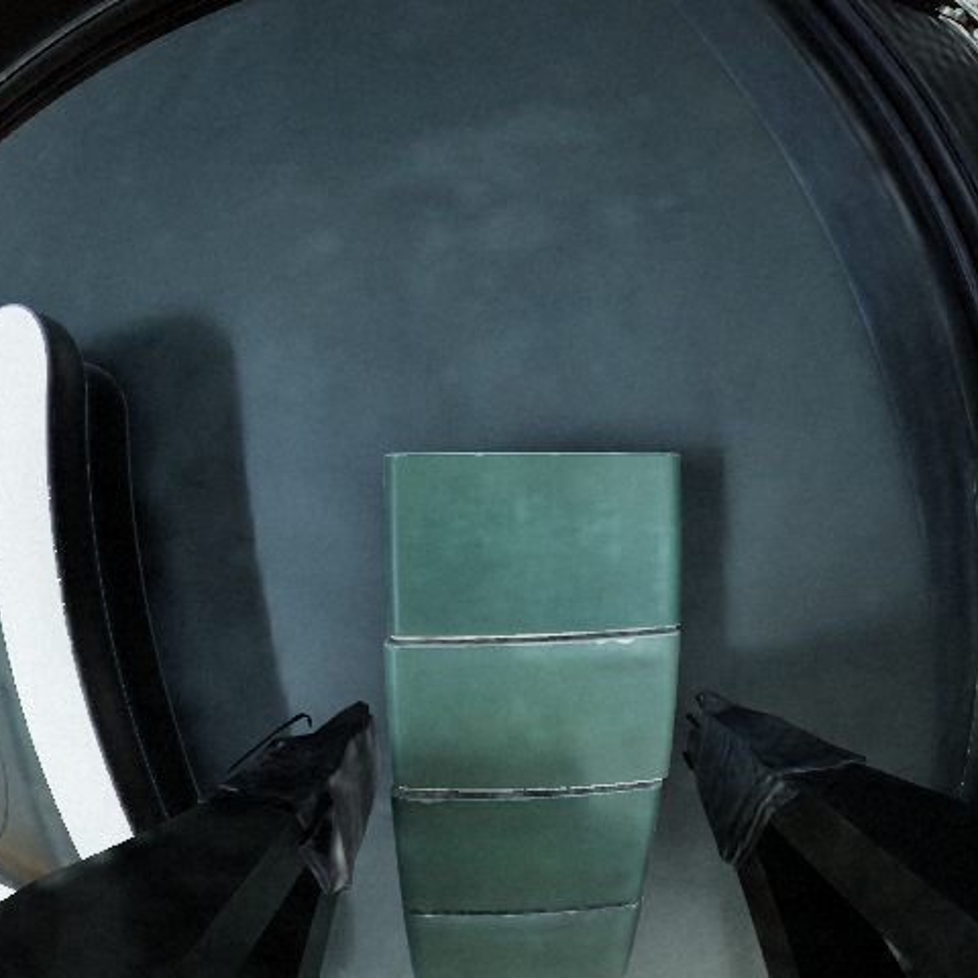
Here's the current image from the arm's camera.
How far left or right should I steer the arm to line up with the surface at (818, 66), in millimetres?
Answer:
About 101 mm to the right, I think.
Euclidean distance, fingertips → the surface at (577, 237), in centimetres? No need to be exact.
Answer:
Estimated at 9 cm.
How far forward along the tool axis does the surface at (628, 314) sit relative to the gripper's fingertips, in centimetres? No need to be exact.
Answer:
4 cm from the fingertips.
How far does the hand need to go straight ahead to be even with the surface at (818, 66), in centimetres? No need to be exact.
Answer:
9 cm more.
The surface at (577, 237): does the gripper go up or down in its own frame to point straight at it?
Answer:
It's up.
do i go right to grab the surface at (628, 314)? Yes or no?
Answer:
Yes.
